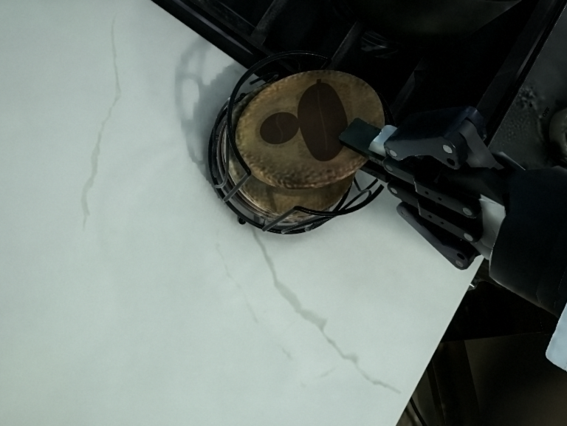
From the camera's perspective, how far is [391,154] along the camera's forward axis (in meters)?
0.480

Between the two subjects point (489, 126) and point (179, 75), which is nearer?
point (179, 75)

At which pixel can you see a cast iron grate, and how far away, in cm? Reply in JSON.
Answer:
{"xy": [495, 97], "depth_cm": 66.4}

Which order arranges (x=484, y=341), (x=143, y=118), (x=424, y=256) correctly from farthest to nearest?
(x=484, y=341)
(x=424, y=256)
(x=143, y=118)

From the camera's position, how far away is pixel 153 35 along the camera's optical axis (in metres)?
0.619

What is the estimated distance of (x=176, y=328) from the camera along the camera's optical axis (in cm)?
57.8

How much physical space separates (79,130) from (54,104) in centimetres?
2.6

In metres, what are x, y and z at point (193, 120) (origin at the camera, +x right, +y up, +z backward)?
(-0.068, 0.070, -0.614)

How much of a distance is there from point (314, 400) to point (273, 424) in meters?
0.036

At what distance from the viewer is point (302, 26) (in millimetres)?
681

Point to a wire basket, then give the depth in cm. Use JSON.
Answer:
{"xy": [232, 101], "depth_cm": 53.8}

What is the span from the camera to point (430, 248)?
649 millimetres

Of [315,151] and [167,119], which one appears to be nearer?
[315,151]

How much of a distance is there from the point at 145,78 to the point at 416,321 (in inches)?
10.96

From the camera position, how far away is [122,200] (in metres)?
0.586

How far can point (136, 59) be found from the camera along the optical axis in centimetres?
61.1

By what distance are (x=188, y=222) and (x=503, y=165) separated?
0.244 metres

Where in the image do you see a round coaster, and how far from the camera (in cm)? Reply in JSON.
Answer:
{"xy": [269, 145], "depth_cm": 53.8}

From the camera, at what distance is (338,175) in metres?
0.514

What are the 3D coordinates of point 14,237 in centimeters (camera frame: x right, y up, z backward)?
(-18.6, -1.7, -55.8)
